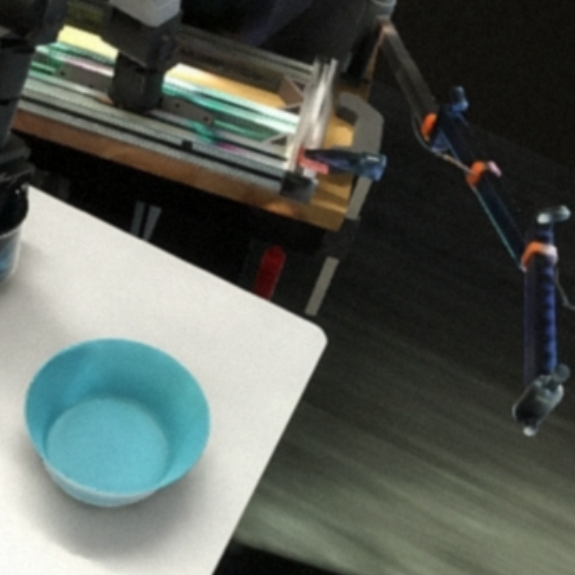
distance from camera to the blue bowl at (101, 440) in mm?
1011 mm

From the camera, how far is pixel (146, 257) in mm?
1203 mm

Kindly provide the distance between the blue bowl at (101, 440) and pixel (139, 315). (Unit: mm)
175 mm

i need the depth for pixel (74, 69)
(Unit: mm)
1250 mm

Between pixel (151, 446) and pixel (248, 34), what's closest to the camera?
pixel (151, 446)

